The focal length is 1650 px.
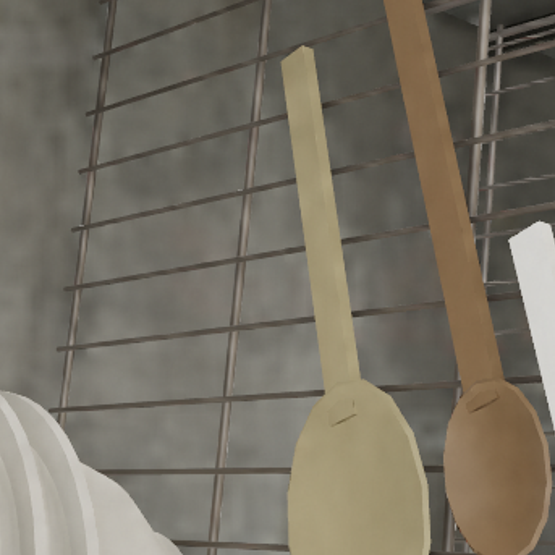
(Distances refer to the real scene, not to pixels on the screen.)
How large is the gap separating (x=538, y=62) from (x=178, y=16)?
24.9cm

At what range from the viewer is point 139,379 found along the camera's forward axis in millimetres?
722

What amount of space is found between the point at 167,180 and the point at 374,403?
0.25m

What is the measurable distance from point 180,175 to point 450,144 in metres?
0.25

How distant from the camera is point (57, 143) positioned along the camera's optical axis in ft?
2.32

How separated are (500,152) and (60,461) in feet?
1.40

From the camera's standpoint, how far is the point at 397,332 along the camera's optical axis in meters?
0.83

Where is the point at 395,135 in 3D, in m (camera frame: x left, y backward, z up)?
(-0.060, -0.840, 0.072)

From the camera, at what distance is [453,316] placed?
1.642ft

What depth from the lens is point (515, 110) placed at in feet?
2.96

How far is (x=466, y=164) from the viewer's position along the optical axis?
87.2 cm

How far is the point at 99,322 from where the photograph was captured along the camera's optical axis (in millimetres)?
711

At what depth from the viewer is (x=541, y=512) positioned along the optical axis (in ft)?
1.51

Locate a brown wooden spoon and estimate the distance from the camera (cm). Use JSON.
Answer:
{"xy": [479, 465], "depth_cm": 48.6}

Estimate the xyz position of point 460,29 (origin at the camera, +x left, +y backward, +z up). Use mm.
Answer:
(-97, -880, 132)
